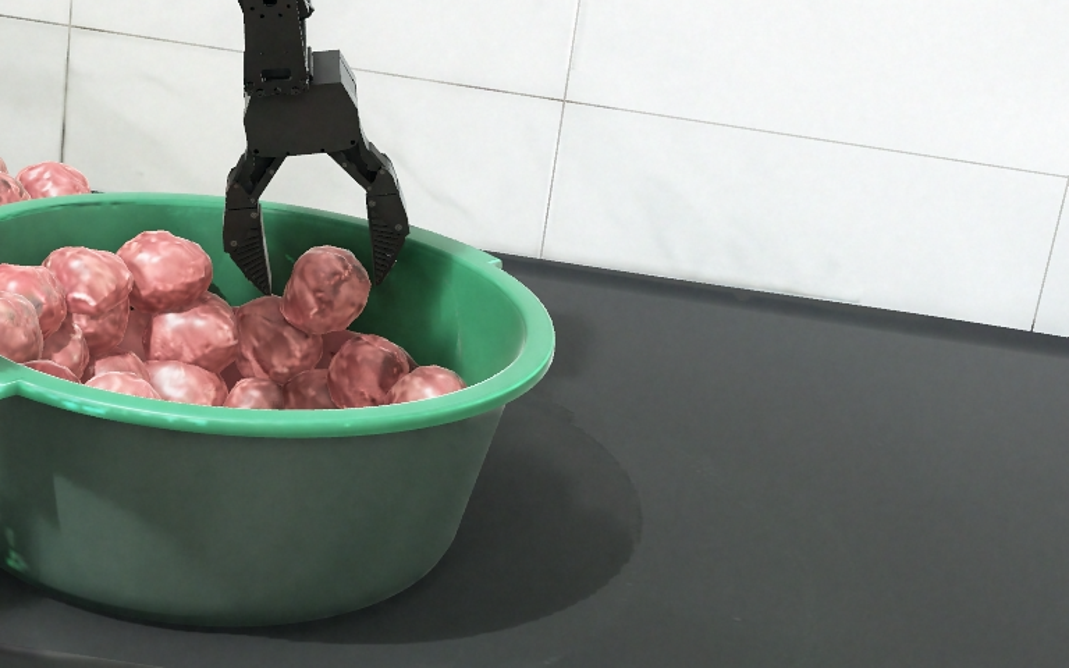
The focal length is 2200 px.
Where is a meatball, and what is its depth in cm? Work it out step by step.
Location: (320, 301)
Endpoints: (310, 333), (344, 249)
Size in pixels = √((344 − 310)² + (333 − 249)²) = 91 px
True size ≈ 6.9 cm
Depth = focal length × true size / size in pixels = 2200 × 6.9 / 91 = 166.8 cm
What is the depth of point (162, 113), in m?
2.057
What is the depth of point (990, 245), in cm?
205.2
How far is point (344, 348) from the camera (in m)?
1.617
